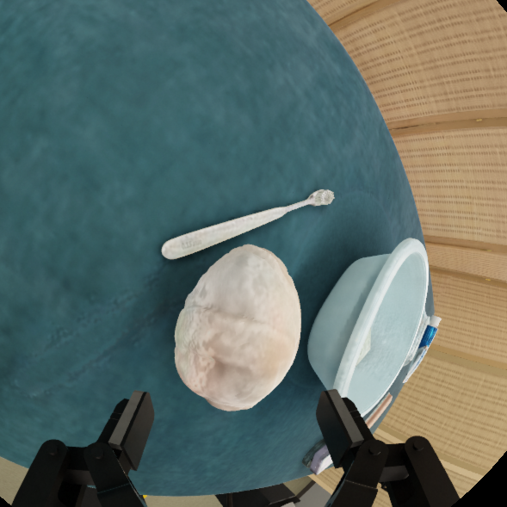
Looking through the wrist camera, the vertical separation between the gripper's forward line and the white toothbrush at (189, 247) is seven centimetres up.
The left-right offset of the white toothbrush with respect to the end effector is three centimetres left.
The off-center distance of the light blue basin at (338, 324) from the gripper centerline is eleven centimetres right.
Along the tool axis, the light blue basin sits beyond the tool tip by twelve centimetres.
